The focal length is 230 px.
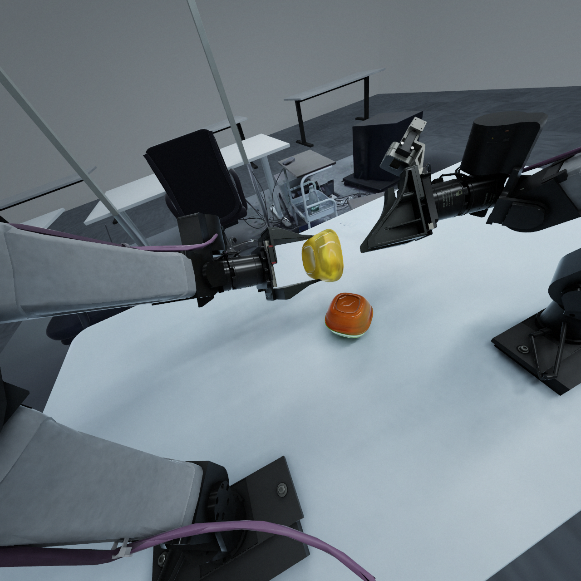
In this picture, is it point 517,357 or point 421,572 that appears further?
point 517,357

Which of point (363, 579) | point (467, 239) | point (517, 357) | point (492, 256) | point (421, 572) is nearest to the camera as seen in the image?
point (363, 579)

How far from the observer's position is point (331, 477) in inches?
13.53

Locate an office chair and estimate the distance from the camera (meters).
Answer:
[184,168], 1.425 meters

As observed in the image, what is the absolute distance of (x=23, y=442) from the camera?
0.375 ft

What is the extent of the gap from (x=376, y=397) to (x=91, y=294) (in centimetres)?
42.8

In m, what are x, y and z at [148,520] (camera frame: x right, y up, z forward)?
(-0.114, -0.185, 0.181)

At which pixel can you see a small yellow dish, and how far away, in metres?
(323, 246), 0.378 metres

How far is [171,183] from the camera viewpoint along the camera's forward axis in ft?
4.739

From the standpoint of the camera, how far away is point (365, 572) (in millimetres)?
193

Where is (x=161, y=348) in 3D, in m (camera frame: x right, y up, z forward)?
(-0.347, -0.156, 0.608)

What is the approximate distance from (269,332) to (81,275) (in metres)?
0.428

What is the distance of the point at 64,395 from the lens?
22.58 inches

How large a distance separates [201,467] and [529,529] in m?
0.393

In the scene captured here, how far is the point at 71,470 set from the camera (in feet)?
0.450

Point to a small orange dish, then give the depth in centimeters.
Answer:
(343, 312), 45.0 centimeters

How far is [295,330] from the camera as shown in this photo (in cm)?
54.6

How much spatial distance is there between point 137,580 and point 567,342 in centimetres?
73.8

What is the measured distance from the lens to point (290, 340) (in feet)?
1.739

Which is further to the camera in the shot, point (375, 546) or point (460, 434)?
point (460, 434)
